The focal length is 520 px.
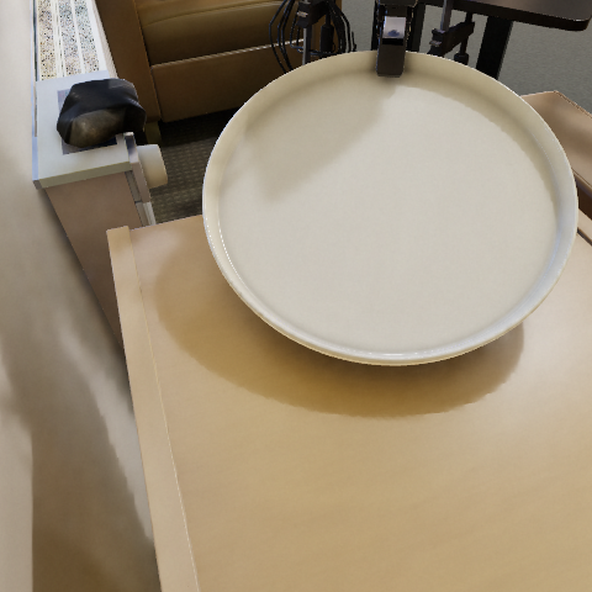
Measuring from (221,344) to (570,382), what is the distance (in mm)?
235

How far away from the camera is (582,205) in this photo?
0.547 m

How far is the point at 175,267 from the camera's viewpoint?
41.7 centimetres

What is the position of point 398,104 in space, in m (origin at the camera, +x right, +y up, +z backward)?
(0.083, 0.153, -0.418)

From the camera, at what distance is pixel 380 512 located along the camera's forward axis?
28.2 cm

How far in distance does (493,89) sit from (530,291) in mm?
171

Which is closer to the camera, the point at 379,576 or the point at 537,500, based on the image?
the point at 379,576

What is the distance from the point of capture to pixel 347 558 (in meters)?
0.267

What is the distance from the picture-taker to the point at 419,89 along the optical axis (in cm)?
42.3

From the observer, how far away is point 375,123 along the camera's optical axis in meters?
0.411

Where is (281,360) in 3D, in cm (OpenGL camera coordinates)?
(-0.9, -4.4, -35.3)

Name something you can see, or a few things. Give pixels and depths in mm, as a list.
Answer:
- knob (154, 159): 778 mm
- white plate (328, 178): 392 mm

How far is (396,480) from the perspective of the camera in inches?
11.58

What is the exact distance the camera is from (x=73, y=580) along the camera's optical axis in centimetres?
45.2

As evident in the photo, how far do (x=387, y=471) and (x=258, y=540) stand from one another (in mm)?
82

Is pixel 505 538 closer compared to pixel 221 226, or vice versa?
pixel 505 538

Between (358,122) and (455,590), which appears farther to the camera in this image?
(358,122)

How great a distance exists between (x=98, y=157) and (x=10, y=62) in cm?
21.0
